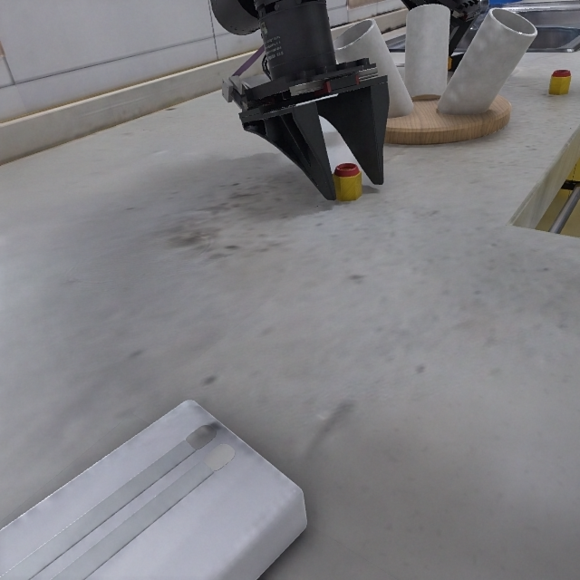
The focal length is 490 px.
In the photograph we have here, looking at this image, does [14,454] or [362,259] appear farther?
[362,259]

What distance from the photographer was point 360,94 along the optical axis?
0.412 m

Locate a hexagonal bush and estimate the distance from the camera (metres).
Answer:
[347, 189], 0.412 metres

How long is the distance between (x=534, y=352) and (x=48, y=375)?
0.834 feet

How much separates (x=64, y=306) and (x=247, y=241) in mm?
135

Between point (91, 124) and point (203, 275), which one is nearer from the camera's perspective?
point (203, 275)

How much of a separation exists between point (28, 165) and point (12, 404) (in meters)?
0.443

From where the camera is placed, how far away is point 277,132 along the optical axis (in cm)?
42.9

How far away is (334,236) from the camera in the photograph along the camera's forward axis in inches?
14.48

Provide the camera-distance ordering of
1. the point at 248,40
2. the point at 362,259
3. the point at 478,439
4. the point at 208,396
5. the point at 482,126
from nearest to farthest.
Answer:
the point at 478,439
the point at 208,396
the point at 362,259
the point at 482,126
the point at 248,40

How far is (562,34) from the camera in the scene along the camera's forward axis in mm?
1150

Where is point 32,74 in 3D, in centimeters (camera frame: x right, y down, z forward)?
(-33.0, -27.6, 63.1)

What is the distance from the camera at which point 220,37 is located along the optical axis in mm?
865

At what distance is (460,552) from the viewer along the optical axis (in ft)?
0.552

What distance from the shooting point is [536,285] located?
0.958 ft

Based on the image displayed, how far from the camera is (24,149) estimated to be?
2.061 ft

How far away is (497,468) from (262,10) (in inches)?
14.52

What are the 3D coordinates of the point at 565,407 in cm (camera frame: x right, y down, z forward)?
(12.1, 5.1, 21.5)
